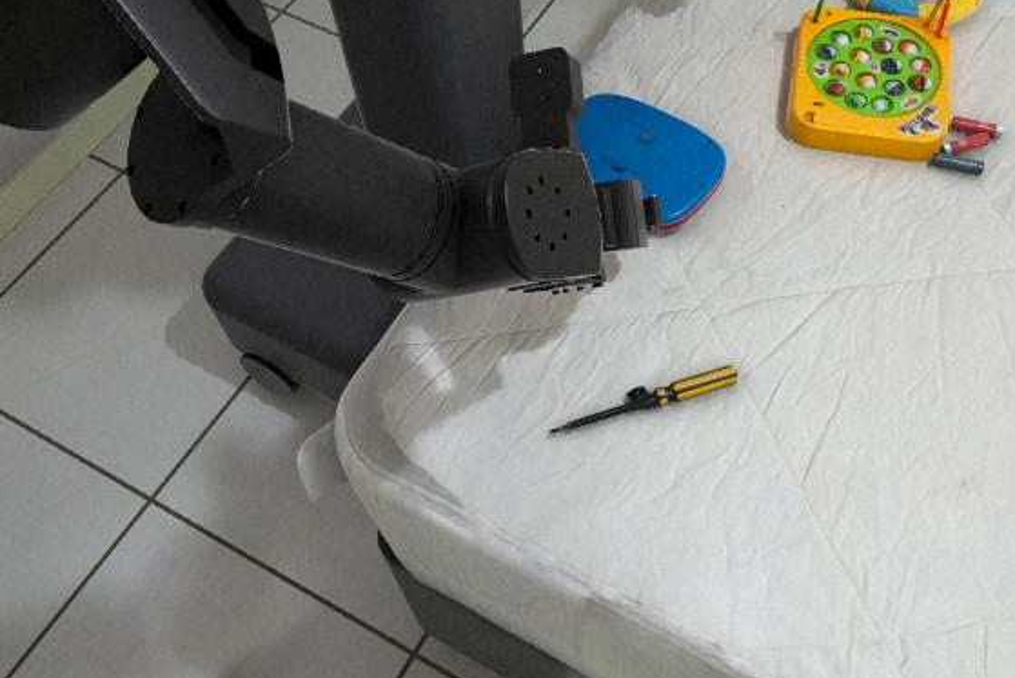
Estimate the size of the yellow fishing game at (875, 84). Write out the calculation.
Physical span: about 16.0 cm
Opposite edges: (791, 74), (949, 94)
Span in pixels = sqrt((949 - 791)^2 + (94 - 74)^2) = 159 px
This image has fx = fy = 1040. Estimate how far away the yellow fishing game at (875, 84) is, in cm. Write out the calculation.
Depth = focal length * physical span / span in pixels = 1040 * 16.0 / 159 = 104.7 cm
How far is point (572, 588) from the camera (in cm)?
86.1
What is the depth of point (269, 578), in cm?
151.6
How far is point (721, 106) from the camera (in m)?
1.087
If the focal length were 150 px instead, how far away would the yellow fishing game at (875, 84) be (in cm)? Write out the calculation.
Depth = focal length * physical span / span in pixels = 150 * 16.0 / 159 = 15.1 cm
